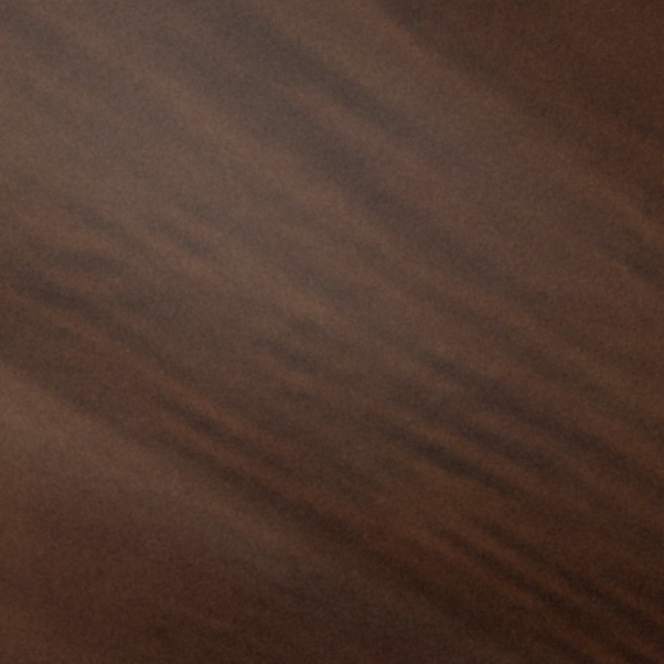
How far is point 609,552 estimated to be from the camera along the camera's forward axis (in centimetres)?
16.8

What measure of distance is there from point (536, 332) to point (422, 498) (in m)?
0.030

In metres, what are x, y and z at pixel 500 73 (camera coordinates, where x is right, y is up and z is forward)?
(0.023, 0.035, 0.159)

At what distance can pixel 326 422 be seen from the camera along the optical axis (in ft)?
0.547

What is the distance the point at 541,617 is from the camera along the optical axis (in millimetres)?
169

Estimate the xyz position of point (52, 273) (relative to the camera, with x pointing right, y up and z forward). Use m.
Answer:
(-0.040, 0.008, 0.165)

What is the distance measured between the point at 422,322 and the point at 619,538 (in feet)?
0.146

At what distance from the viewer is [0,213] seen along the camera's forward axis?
0.539ft

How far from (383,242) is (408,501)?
0.126ft

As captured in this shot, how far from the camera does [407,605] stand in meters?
0.170

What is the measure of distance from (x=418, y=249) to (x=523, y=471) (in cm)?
3.6

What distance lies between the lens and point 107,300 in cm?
16.5

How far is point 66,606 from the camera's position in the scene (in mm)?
172

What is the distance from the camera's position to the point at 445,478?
16.7cm

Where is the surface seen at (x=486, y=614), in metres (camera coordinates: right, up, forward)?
(0.024, -0.043, 0.170)

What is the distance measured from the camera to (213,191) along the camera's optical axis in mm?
163
